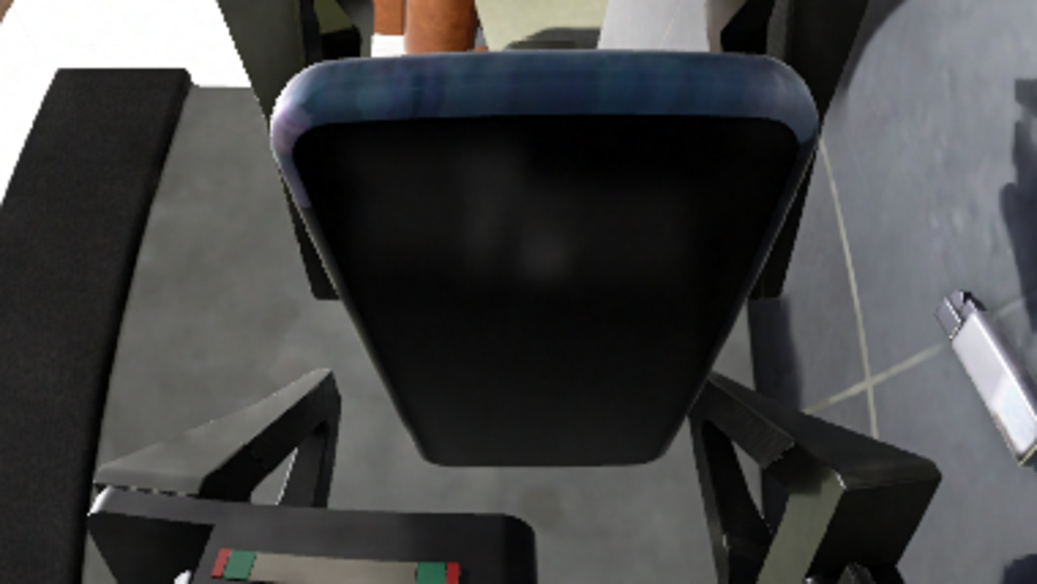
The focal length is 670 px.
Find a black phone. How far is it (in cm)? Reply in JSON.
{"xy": [508, 227], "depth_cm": 10.0}
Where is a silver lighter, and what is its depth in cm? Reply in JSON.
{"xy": [1016, 416], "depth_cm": 18.1}
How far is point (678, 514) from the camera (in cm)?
36.6
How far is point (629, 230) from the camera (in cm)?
10.0
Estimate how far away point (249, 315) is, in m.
0.38
